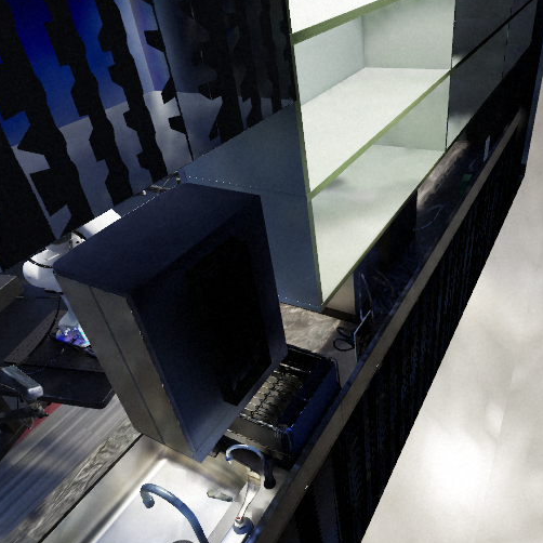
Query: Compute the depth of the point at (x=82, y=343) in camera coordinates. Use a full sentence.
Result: The image puts the point at (x=82, y=343) at a depth of 1878 millimetres.
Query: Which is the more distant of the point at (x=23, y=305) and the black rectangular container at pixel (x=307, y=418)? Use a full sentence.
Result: Of the two, the point at (x=23, y=305) and the black rectangular container at pixel (x=307, y=418), the farther is the point at (x=23, y=305).
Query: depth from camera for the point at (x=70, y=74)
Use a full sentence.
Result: From the lens, the point at (x=70, y=74) is about 852 millimetres away.
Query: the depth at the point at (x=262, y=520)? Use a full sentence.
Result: The camera is separated from the point at (x=262, y=520) by 1082 millimetres.
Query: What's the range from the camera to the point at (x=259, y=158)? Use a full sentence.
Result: In camera coordinates, the point at (x=259, y=158) has a depth of 948 millimetres.
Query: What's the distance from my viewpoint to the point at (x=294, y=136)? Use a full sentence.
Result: The distance between the lens and the point at (x=294, y=136) is 872 millimetres.
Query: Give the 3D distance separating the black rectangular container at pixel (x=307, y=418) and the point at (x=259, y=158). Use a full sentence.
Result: Taking depth into account, the black rectangular container at pixel (x=307, y=418) and the point at (x=259, y=158) are 701 millimetres apart.
